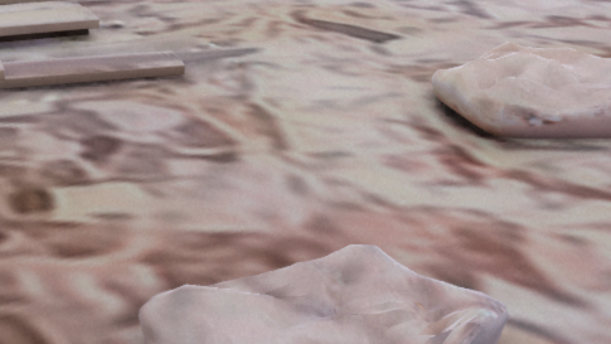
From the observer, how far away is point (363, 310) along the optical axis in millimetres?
215

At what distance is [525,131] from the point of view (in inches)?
14.13

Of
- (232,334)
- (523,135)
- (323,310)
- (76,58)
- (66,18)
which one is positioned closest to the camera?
(232,334)

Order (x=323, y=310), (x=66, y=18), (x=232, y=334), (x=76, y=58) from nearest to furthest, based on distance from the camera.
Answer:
(x=232, y=334), (x=323, y=310), (x=76, y=58), (x=66, y=18)

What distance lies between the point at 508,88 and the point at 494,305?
156 millimetres

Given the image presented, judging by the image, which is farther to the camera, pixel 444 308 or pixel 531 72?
pixel 531 72

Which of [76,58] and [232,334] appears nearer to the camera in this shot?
[232,334]

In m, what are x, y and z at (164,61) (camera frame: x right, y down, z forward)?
(-0.068, -0.053, 0.404)

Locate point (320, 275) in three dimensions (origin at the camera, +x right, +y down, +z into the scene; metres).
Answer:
(0.004, 0.028, 0.229)

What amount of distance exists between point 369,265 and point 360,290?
10 mm

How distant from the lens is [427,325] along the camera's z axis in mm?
214

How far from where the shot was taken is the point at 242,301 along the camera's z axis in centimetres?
21.4

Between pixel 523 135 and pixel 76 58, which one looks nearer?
pixel 523 135

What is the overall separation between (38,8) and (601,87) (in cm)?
29.5

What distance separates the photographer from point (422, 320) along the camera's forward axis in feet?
0.71

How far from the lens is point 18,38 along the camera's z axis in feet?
1.39

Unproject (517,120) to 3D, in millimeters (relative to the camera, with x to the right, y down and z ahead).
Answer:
(91, -22, 356)

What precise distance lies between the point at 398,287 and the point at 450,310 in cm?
1.6

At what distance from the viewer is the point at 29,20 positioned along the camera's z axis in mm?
422

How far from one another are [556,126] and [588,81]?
3.8 cm

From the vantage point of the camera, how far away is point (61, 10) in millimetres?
440

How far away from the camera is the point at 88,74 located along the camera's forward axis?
0.38 metres
